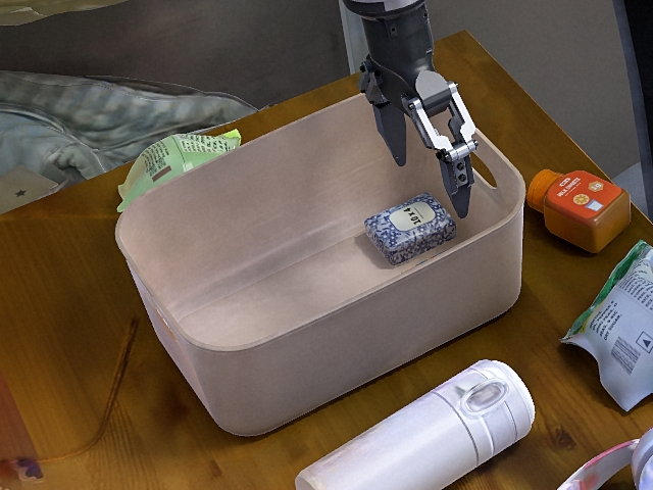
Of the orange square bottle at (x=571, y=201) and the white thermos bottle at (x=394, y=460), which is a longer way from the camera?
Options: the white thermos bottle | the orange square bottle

the orange square bottle

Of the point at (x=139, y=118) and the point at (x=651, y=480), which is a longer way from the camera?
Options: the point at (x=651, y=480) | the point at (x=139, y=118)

the point at (x=139, y=118)

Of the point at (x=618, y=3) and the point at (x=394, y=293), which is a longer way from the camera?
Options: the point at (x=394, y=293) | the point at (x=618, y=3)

the point at (x=618, y=3)

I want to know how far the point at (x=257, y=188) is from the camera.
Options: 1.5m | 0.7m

1.5m

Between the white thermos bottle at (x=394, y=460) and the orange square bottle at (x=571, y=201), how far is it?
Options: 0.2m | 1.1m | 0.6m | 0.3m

0.3m

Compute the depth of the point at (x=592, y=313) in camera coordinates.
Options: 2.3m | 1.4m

1.4m

